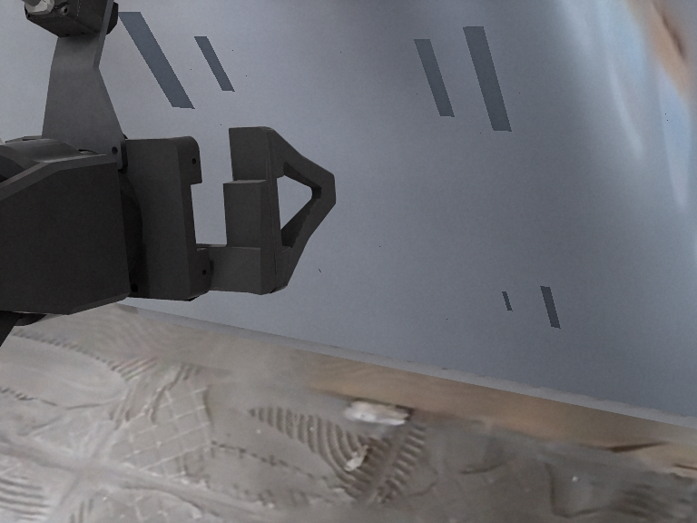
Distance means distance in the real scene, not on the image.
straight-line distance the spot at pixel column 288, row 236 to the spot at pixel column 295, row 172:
28mm
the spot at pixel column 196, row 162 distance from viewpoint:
488mm
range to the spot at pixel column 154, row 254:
495mm
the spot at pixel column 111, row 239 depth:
469mm
